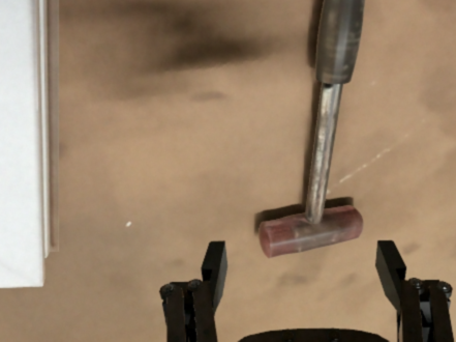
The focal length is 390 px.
To get my fingers lined up with the mallet seen at (342,46), which way and how far do I move sideways (centimeters)? Return JSON. Positive means right.
Answer: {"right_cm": 3.0}
How far does the surface at (30,117) sit from the gripper fingertips (centimeters)? Return JSON.
Answer: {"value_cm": 15.9}
remaining fingertip advance to the mallet seen at (342,46) (centimeters)? Return JSON.
Answer: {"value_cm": 10.6}
Left or right of the gripper: the surface at (22,158)? Return JSON.
Answer: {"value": "left"}
In the approach direction, what's the distance between the fingertips and the surface at (22,158) (centimeters)? Return JSON.
Answer: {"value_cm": 4.7}
